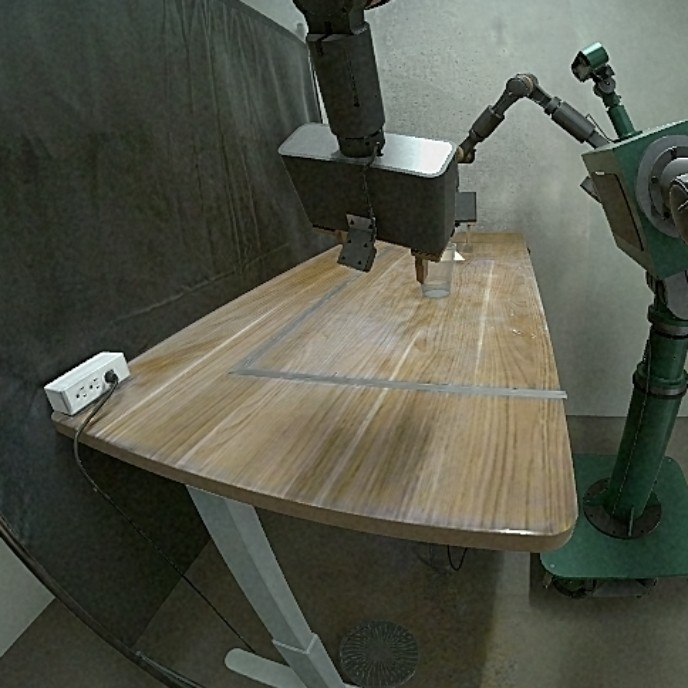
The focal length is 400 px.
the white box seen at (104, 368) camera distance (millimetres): 583
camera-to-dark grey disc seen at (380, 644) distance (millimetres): 834
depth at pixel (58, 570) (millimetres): 494
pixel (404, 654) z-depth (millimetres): 821
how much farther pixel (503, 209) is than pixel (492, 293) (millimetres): 673
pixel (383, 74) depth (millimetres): 1426
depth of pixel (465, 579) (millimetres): 1061
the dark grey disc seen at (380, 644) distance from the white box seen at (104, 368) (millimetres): 903
